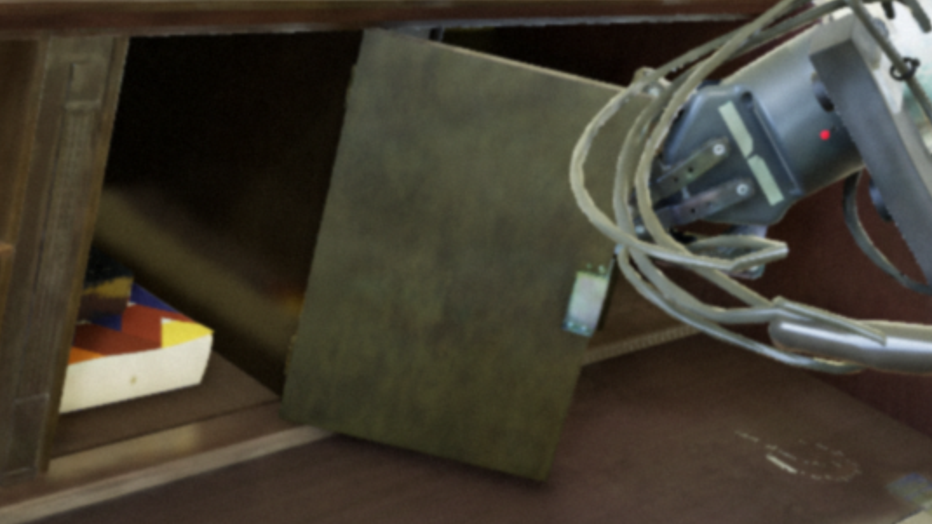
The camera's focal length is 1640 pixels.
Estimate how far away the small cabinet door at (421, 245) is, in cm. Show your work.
Actual size ≈ 15.4 cm
Endpoints: (320, 221), (607, 289)
Apparent size = √((607 - 320)² + (289 - 221)²) = 295 px
Distance from the camera = focal length · actual size / apparent size = 1640 · 15.4 / 295 = 85.6 cm
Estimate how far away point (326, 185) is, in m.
0.874
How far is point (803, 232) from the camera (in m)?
1.139
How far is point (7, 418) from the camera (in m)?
0.761
